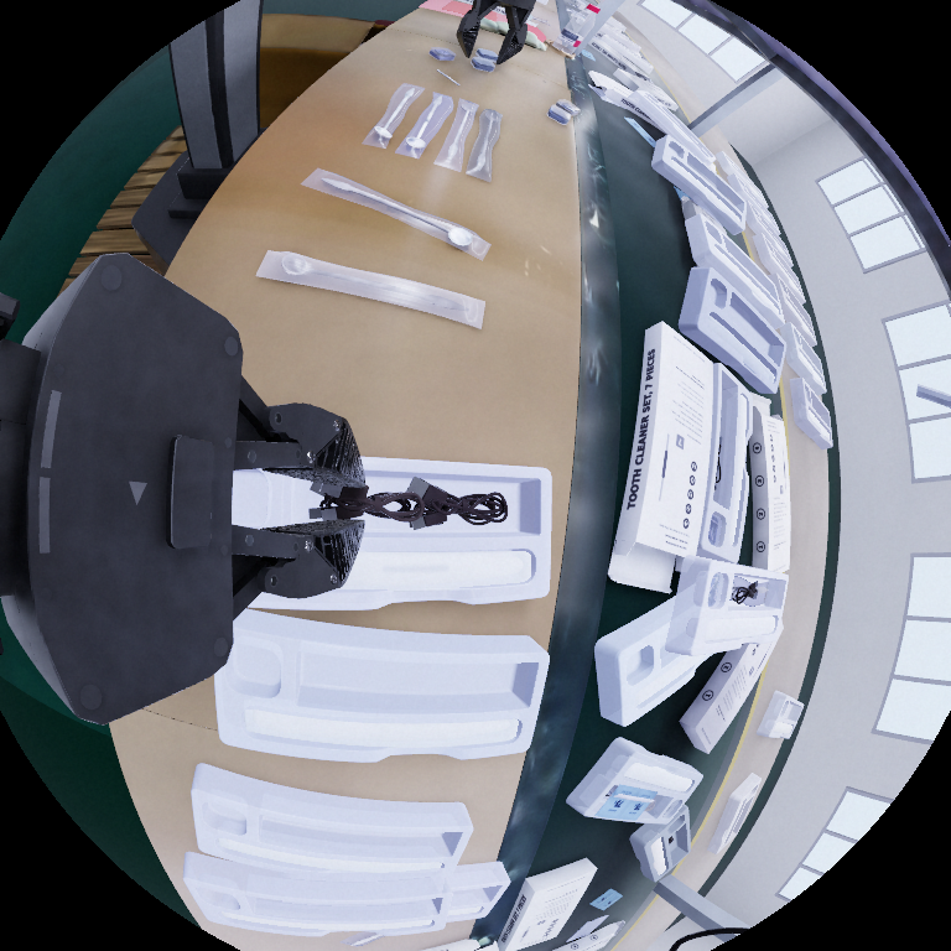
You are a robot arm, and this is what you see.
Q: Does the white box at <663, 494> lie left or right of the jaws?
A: The answer is right.
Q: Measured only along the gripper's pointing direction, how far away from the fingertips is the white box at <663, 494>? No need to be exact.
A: 6 inches more.
